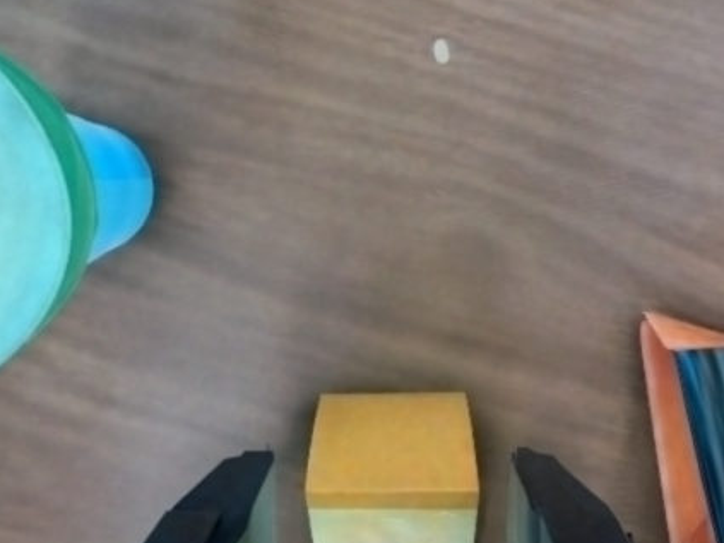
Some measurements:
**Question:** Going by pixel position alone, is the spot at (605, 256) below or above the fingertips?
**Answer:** Above

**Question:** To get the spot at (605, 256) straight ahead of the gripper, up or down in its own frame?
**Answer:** Up

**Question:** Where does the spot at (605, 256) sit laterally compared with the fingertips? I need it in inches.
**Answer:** Right by 2.1 in

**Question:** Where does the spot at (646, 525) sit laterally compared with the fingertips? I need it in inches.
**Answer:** Right by 2.6 in

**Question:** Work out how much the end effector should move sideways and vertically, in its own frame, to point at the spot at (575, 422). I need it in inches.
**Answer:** Right by 1.8 in, up by 0.5 in

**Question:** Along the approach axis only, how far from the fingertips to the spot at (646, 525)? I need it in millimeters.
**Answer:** 17 mm

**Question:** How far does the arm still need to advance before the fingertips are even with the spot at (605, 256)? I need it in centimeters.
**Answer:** 1.6 cm

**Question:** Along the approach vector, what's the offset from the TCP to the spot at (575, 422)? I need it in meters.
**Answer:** 0.017 m

